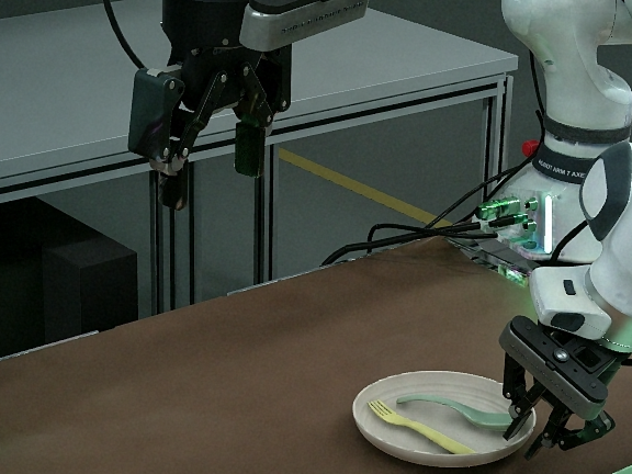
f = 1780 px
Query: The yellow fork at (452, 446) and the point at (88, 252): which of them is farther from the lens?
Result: the point at (88, 252)
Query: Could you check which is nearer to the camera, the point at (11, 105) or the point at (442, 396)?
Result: the point at (442, 396)
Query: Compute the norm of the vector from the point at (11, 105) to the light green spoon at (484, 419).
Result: approx. 1.33 m
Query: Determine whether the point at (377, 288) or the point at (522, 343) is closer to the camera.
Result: the point at (522, 343)
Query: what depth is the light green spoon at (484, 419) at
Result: approx. 1.95 m
